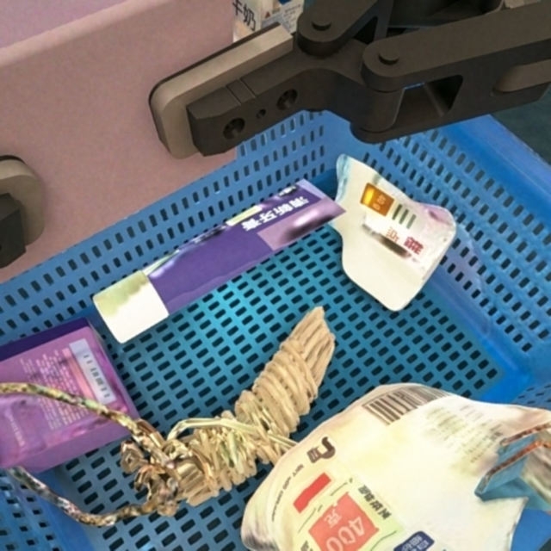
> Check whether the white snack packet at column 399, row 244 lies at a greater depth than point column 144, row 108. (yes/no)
Yes
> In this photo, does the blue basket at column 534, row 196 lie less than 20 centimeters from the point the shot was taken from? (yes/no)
No
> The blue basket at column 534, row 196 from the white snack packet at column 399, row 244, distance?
8.2 centimeters
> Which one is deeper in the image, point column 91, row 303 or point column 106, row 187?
Point column 91, row 303
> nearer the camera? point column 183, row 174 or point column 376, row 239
Point column 183, row 174
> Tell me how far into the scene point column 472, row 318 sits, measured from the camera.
35.4 centimeters
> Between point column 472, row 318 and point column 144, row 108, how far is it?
28.8 centimeters
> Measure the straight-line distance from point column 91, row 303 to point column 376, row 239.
18.6 centimeters
